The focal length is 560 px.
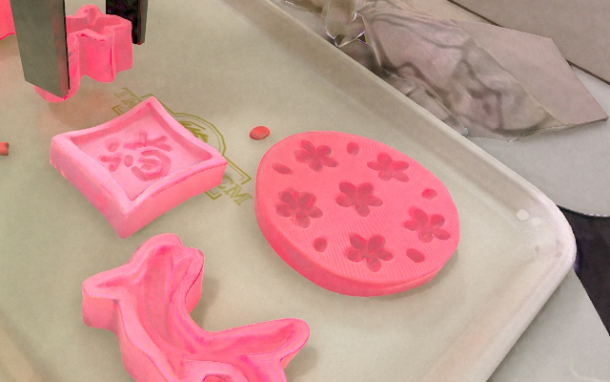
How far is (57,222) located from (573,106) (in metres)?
0.367

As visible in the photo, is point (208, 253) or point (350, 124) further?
point (350, 124)

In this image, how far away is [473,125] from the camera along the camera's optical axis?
1.246 feet

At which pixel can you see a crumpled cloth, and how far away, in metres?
[507,101], 0.391 metres

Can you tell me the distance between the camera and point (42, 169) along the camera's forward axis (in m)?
0.267

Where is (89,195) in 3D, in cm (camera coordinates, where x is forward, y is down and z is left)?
(25.9, 0.2, 9.9)

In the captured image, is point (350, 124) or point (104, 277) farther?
point (350, 124)

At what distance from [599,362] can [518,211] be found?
0.091 m

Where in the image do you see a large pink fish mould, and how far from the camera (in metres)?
[143,287], 0.213 metres

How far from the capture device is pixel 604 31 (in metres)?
0.560

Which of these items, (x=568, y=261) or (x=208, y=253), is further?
(x=568, y=261)

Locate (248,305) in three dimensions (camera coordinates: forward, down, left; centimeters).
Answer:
(24.2, 4.9, 2.4)

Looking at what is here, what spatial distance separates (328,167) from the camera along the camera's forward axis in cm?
29.5

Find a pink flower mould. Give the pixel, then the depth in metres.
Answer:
(376, 206), 0.288 metres

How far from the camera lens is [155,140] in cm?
28.5

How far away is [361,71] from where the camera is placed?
37.4 cm

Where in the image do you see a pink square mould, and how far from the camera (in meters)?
[143, 168], 0.270 meters

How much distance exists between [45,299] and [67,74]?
105 mm

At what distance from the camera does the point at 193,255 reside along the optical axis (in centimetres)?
22.4

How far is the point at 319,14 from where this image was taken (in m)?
0.450

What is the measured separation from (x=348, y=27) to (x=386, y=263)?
0.215 m
